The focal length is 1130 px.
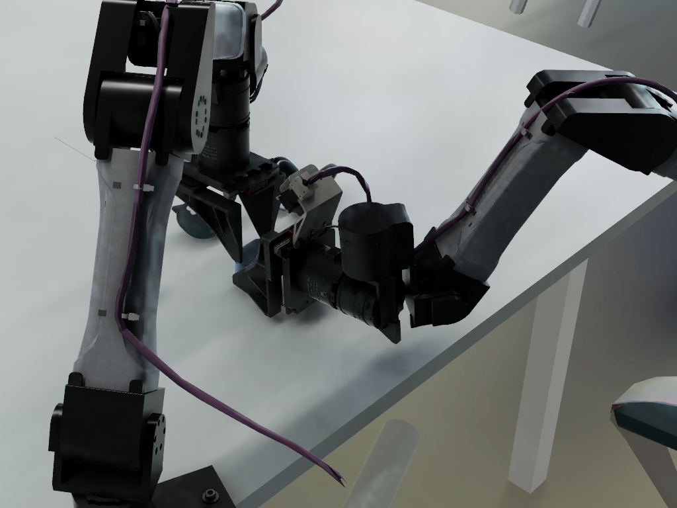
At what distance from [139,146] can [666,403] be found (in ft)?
2.21

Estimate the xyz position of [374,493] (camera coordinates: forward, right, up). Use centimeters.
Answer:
(112.5, 3.6, -23.9)

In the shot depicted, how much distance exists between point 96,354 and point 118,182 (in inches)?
5.49

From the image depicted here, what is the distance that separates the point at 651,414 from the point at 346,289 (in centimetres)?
37.7

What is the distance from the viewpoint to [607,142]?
1058 millimetres

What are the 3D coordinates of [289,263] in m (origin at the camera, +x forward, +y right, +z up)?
(1.179, -0.051, -0.010)

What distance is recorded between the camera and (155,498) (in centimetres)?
100.5

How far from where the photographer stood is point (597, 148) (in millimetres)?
1060

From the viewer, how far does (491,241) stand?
3.698 feet

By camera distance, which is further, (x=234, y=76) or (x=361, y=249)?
(x=234, y=76)

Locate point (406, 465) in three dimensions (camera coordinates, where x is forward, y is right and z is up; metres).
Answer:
(1.178, 0.071, -0.221)

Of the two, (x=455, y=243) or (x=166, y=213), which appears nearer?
(x=166, y=213)

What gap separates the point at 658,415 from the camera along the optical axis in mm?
1243

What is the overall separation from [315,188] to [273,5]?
244mm

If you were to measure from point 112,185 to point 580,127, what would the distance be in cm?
43.2

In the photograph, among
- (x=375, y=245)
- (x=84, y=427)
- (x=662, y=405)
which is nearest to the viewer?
(x=84, y=427)

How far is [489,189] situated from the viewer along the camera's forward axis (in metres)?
1.11

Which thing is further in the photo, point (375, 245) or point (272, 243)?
point (272, 243)

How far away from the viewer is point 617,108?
3.440 feet

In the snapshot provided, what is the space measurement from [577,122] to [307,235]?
310 millimetres

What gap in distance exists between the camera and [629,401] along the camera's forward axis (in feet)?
4.15

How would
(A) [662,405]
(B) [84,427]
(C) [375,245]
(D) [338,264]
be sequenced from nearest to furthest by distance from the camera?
(B) [84,427]
(C) [375,245]
(D) [338,264]
(A) [662,405]

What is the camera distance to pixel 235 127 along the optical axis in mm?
1193
